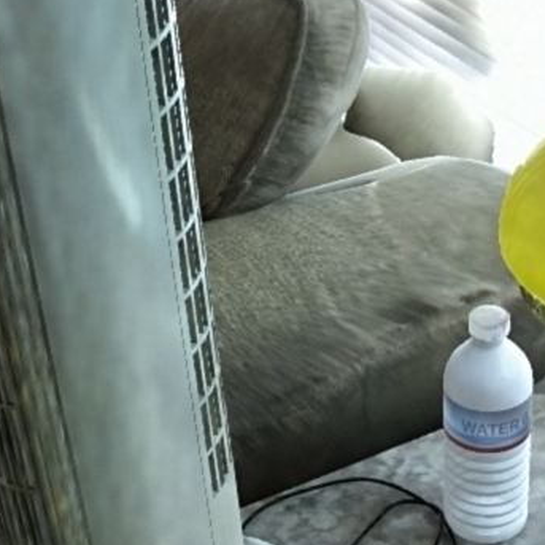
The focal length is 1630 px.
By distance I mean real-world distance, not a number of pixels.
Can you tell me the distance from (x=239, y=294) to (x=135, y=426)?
0.371m

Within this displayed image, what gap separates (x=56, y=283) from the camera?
86.8 cm

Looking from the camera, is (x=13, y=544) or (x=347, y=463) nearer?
(x=13, y=544)

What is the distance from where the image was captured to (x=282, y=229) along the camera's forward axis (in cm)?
136.1

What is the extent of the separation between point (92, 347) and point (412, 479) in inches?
19.20

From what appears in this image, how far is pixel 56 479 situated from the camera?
3.106 ft

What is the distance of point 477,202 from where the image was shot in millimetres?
1410

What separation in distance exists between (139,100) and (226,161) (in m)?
0.543

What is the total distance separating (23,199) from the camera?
2.738 feet

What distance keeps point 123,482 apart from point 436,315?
0.458 m

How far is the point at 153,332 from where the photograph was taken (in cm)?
91.8

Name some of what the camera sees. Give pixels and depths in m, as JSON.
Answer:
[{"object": "water bottle", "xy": [493, 490], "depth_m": 1.214}]

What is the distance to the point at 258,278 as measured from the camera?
1.314 metres

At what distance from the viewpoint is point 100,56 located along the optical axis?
81.2 centimetres

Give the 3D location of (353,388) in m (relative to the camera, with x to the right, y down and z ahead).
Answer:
(0.065, 0.094, 1.316)

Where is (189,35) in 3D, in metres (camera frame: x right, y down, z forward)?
(-0.073, -0.208, 1.440)
